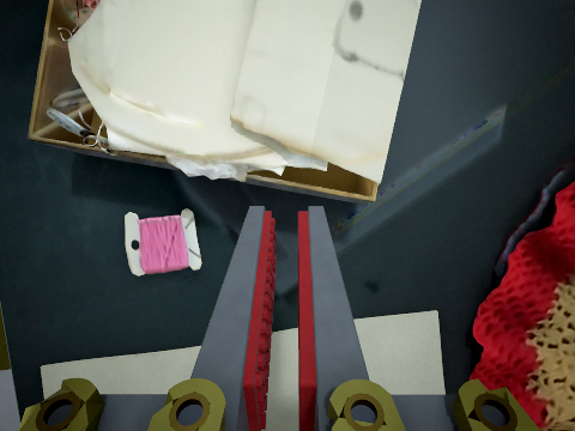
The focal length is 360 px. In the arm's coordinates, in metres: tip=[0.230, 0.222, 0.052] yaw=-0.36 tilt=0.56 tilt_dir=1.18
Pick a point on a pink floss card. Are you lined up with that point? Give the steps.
Pink floss card: at (163, 243)
Going straight down, the gripper lands at: (287, 222)
Error right in the image ≈ -0.071 m
Error up in the image ≈ -0.012 m
Image right, in the arm's axes = (cos(yaw), sin(yaw)) = (cos(-0.36), sin(-0.36)) = (0.936, -0.352)
Image up, in the arm's axes = (-sin(yaw), cos(yaw)) = (0.352, 0.936)
Move = error right * image right + error up * image up = -0.071 * (0.936, -0.352) + (-0.012) * (0.352, 0.936) = (-0.071, 0.014) m
New position = tip + move = (0.230, 0.222) + (-0.071, 0.014) = (0.159, 0.236) m
Length of the move = sqrt((-0.071)^2 + 0.014^2) = 0.072 m
Lined up (within 0.02 m)? 0.072 >= 0.02, so no
